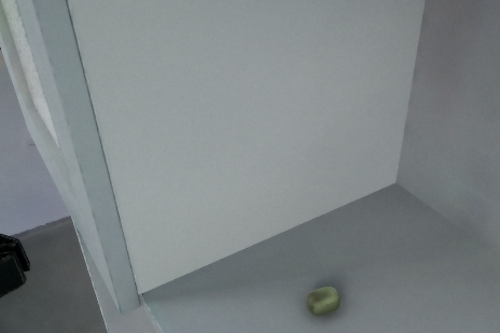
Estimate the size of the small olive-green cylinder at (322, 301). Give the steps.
Physical span ≈ 2.3 cm
Opposite edges: (307, 306), (339, 296)
Span in the image = √((339 − 307)² + (306 − 296)²) = 34 px
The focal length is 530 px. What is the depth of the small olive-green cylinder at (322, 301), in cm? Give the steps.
Distance from the camera = focal length × physical span / span in the image = 530 × 2.3 / 34 = 35.9 cm
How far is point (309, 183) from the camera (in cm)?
41.7
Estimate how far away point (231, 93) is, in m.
0.333
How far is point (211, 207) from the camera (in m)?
0.375
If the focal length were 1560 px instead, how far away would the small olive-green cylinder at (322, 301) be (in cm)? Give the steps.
Distance from the camera = focal length × physical span / span in the image = 1560 × 2.3 / 34 = 105.5 cm
